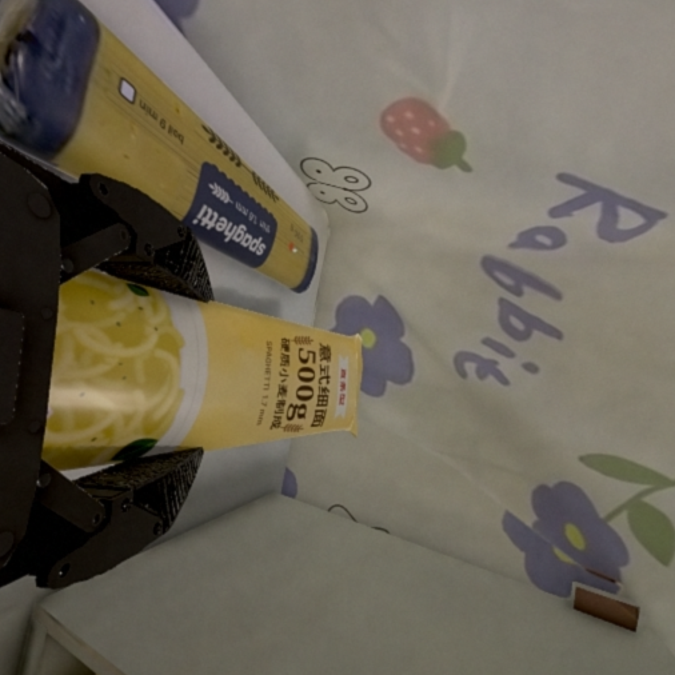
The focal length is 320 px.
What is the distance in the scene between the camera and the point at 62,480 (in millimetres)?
86

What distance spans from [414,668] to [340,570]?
3.82 inches

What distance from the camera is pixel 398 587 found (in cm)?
26.5

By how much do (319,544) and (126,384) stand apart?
0.265m

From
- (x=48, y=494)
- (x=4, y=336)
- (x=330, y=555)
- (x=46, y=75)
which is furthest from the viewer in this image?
(x=330, y=555)

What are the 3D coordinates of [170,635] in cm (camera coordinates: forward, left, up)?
(18.0, 9.9, -17.7)

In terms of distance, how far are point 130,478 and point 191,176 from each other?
0.613ft

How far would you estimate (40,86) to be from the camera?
147 mm

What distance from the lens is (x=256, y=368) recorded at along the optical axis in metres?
0.193

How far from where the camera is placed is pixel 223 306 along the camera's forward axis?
0.183 m

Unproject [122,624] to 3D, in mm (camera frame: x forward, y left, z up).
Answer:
(181, 128, -172)

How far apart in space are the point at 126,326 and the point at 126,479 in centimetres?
6.1

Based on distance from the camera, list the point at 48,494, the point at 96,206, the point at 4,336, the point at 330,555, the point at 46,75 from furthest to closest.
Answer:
the point at 330,555 → the point at 46,75 → the point at 96,206 → the point at 48,494 → the point at 4,336

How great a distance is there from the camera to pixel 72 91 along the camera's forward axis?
0.157 metres

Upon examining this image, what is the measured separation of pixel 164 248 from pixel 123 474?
0.092m

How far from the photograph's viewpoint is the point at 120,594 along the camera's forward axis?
0.666 feet

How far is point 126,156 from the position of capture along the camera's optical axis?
0.184 meters

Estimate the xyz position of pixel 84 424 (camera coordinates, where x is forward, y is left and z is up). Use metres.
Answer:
(0.125, 0.099, -0.035)

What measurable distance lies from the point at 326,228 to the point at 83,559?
426 mm

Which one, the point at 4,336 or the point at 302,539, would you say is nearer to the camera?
the point at 4,336

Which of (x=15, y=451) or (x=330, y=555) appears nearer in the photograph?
(x=15, y=451)

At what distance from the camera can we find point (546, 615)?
0.865 feet

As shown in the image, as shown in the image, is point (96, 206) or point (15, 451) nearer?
point (15, 451)
